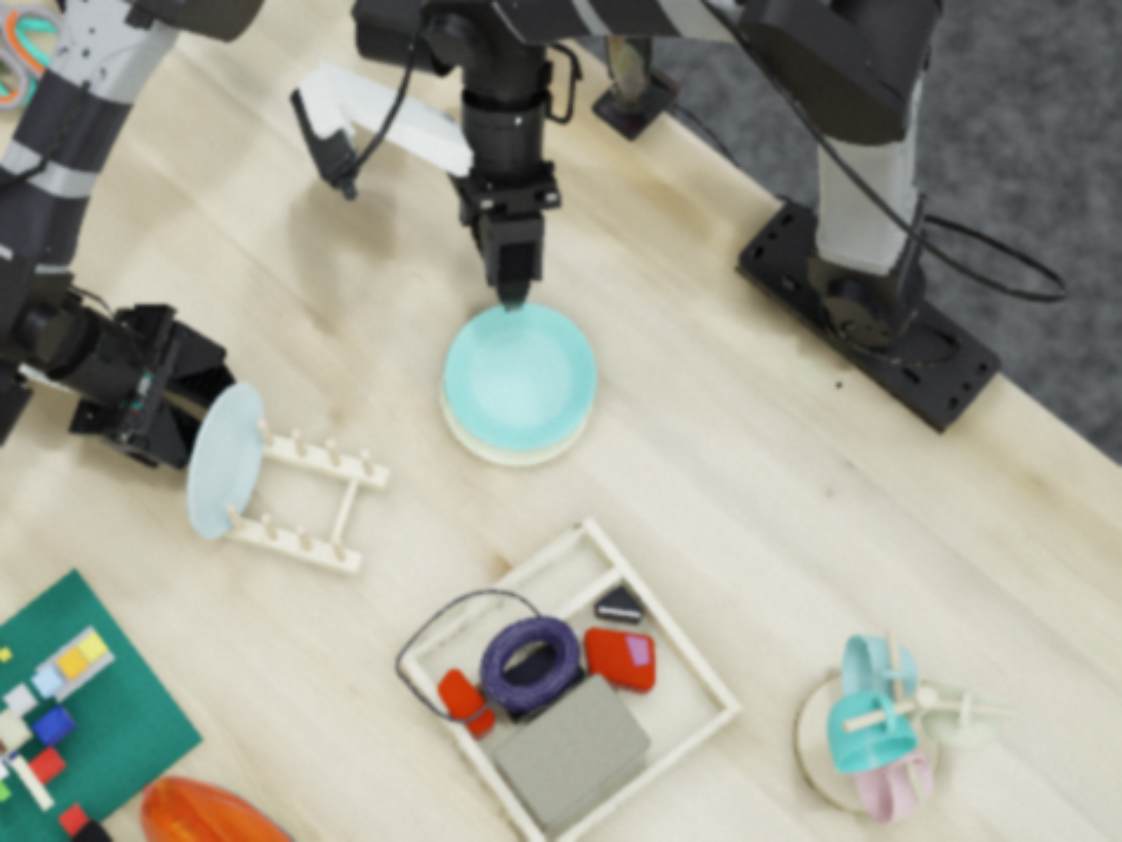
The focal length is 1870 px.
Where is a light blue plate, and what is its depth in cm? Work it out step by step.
Location: (215, 479)
Edge pixels: (200, 537), (251, 384)
Span in pixels = √((251 − 200)² + (537 − 384)²) = 161 px
True span ≈ 11.5 cm
Distance from the camera = focal length × true span ÷ span in pixels = 1870 × 11.5 ÷ 161 = 133.6 cm
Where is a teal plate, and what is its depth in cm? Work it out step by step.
Location: (533, 373)
Edge pixels: (443, 376), (596, 376)
Span in pixels = 596 − 443 = 153 px
True span ≈ 11.5 cm
Distance from the camera = focal length × true span ÷ span in pixels = 1870 × 11.5 ÷ 153 = 140.6 cm
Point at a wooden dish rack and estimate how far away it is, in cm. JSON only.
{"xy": [288, 543], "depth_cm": 136.5}
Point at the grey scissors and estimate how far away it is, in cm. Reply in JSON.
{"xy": [20, 64], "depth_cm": 152.5}
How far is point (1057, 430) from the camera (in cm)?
137.9
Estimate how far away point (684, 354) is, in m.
1.418
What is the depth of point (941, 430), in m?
1.379
